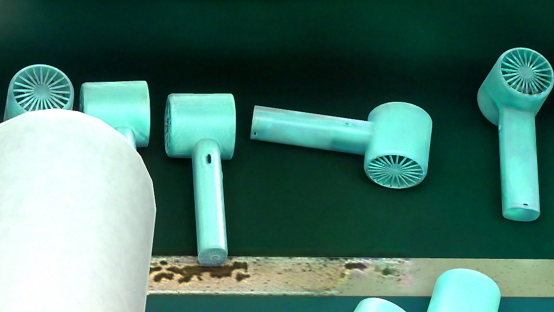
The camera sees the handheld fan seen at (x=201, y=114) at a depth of 1.46 m.
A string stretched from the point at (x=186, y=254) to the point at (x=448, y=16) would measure 0.37 m.
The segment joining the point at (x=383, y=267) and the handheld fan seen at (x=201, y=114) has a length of 0.19 m.
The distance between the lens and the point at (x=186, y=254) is 1.44 m.
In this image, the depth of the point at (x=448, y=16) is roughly 1.64 m.
